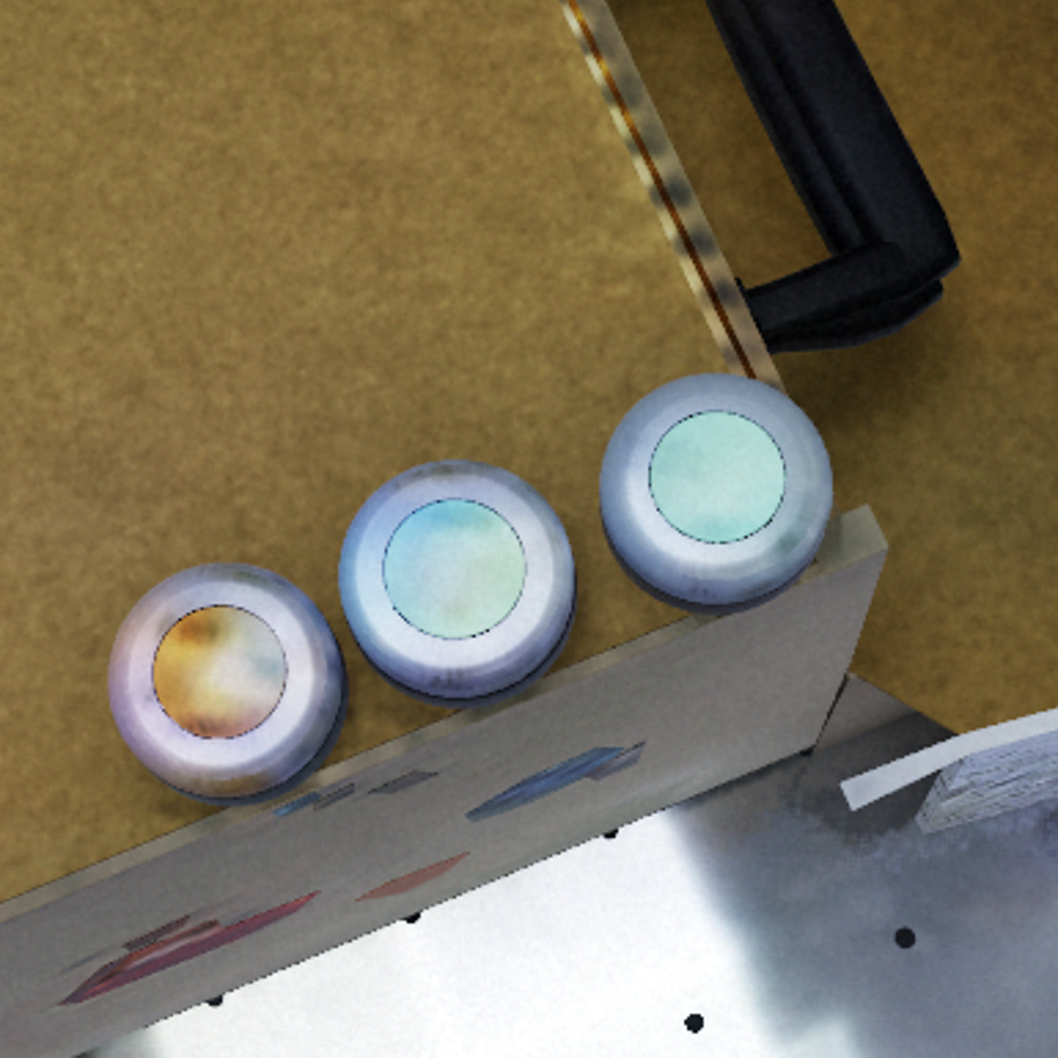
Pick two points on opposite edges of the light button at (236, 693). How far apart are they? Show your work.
True size ≈ 7.6 cm
Edge pixels: (142, 599), (315, 772)
Apparent size = √((315 − 142)² + (772 − 599)²) = 245 px
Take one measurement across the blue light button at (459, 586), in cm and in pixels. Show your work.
True size ≈ 7.6 cm
Edge pixels: (418, 464), (497, 700)
Apparent size = √((497 − 418)² + (700 − 464)²) = 249 px
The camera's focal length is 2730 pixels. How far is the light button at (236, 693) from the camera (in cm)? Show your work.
Distance = focal length × true size ÷ apparent size = 2730 × 7.6 ÷ 245 = 84.7 cm
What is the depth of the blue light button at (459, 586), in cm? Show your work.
Distance = focal length × true size ÷ apparent size = 2730 × 7.6 ÷ 249 = 83.3 cm
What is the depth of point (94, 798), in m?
0.859
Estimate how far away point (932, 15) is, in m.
1.122
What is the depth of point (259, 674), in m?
0.823
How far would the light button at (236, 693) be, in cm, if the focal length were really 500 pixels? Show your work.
Distance = focal length × true size ÷ apparent size = 500 × 7.6 ÷ 245 = 15.5 cm
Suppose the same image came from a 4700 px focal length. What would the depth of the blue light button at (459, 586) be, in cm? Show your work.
Distance = focal length × true size ÷ apparent size = 4700 × 7.6 ÷ 249 = 143.5 cm
